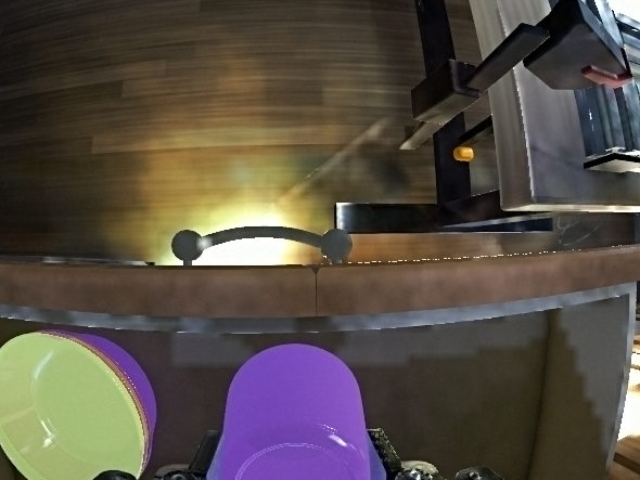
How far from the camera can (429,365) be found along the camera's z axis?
0.262 metres

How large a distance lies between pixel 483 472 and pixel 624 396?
6.83 inches

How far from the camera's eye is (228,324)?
16.3cm

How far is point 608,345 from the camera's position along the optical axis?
0.202 meters

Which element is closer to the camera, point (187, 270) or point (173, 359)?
point (187, 270)

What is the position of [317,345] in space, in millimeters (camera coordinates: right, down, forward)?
(-1, 72, 255)

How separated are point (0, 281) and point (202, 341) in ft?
0.468

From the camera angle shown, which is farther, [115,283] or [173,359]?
[173,359]

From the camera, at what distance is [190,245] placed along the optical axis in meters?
0.190

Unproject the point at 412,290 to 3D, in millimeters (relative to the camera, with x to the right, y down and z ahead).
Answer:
(37, 20, 147)

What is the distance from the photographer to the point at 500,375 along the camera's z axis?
267 mm

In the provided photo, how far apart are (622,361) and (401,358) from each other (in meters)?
0.157

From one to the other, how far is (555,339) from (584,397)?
0.181 feet

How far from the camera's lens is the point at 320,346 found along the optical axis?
0.836 feet

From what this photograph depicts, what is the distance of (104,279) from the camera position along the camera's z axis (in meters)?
0.136

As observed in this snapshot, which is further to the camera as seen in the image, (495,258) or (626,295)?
(626,295)

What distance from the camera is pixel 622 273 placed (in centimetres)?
15.9
